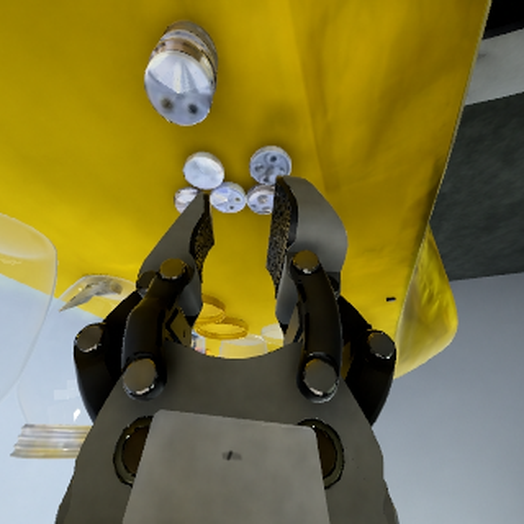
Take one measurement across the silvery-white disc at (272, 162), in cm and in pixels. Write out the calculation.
Real size: about 2.5 cm
Opposite edges: (252, 175), (287, 153)
Size in pixels = sqrt((287 - 252)^2 + (175 - 153)^2) = 41 px
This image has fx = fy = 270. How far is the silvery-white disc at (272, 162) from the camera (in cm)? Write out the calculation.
Depth = focal length * real size / size in pixels = 270 * 2.5 / 41 = 16.5 cm
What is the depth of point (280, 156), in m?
0.156
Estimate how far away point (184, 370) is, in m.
0.069
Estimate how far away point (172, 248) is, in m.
0.100
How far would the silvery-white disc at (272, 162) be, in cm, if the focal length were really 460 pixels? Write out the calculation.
Depth = focal length * real size / size in pixels = 460 * 2.5 / 41 = 28.0 cm
